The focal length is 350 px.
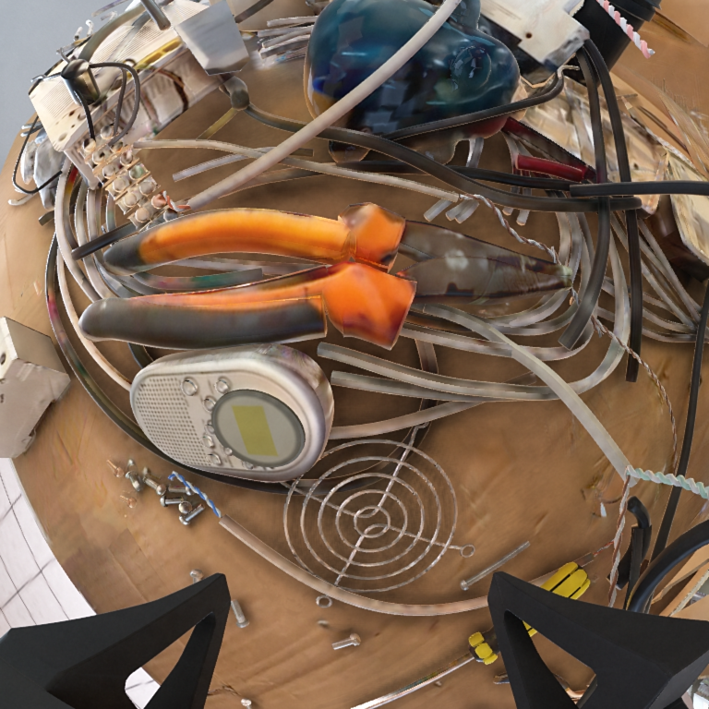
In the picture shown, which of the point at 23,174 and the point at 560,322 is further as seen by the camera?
the point at 23,174

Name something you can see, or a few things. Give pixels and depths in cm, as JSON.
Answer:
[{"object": "terminal strip", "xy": [97, 159], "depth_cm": 10.9}, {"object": "yellow screwdriver", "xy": [485, 641], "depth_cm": 11.9}, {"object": "orange pliers", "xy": [368, 225], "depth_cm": 11.8}, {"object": "silver radio", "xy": [269, 438], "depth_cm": 11.9}, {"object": "wire fan guard", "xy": [416, 427], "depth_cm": 14.9}]

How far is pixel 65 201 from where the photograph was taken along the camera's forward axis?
151 millimetres

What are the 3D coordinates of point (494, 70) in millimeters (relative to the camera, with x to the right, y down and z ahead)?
(78, -158, 135)

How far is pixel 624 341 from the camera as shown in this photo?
0.141 metres

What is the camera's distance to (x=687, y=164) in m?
0.156

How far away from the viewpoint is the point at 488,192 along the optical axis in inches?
5.57

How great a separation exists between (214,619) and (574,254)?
21.3cm

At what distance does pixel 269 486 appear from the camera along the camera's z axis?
144 millimetres

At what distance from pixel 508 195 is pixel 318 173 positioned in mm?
103

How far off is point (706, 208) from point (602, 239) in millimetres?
164

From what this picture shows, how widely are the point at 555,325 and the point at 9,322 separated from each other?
0.942 feet

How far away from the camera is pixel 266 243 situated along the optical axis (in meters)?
0.125

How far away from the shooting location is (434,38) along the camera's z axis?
0.411 ft

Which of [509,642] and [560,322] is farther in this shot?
[560,322]

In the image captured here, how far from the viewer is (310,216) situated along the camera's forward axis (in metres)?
0.122

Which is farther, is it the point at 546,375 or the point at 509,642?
the point at 546,375

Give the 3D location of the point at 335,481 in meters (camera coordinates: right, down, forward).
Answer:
(-0.008, 0.056, 0.146)
